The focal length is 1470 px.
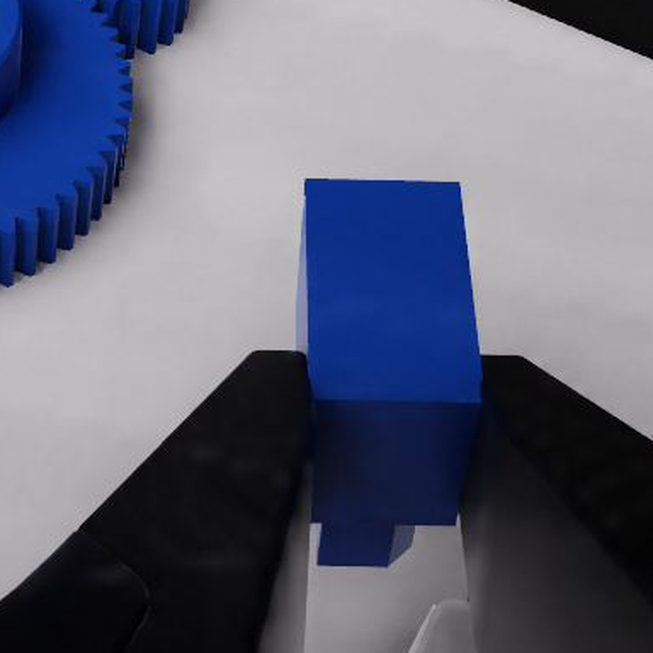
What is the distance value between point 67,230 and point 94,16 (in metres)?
0.034

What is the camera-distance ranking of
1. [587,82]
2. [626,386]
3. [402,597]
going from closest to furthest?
[402,597]
[626,386]
[587,82]

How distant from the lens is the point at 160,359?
0.578 feet

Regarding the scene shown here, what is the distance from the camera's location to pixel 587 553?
8.0 cm

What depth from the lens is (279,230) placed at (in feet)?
0.633

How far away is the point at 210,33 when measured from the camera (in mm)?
215

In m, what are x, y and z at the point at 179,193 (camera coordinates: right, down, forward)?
(-0.019, -0.018, 0.194)

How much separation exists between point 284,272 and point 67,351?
31mm

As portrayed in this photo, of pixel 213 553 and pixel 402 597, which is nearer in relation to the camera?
pixel 213 553

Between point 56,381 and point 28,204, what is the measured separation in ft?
0.071

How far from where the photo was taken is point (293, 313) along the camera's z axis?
184mm

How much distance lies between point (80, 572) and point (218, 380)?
0.346 feet

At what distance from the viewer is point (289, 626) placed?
0.278 feet

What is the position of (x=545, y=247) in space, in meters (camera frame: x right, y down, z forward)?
(0.029, -0.011, 0.200)

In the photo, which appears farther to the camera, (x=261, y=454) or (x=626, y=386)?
(x=626, y=386)

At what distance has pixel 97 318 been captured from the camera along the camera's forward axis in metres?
0.178

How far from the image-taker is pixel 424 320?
0.345 ft
